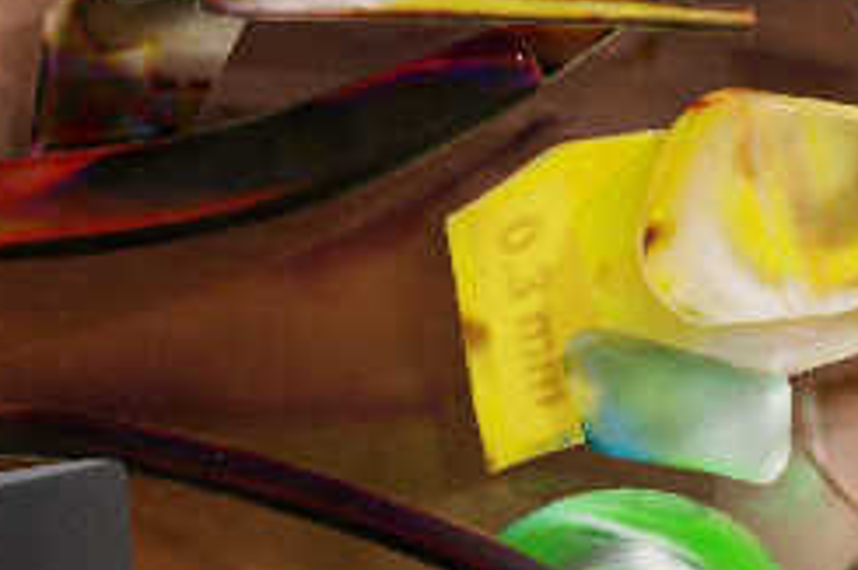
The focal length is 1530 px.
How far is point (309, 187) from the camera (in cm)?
17.4
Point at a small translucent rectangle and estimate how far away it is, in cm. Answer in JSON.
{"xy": [737, 428], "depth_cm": 19.5}
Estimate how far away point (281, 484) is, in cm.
18.3
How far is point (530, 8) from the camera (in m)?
0.169
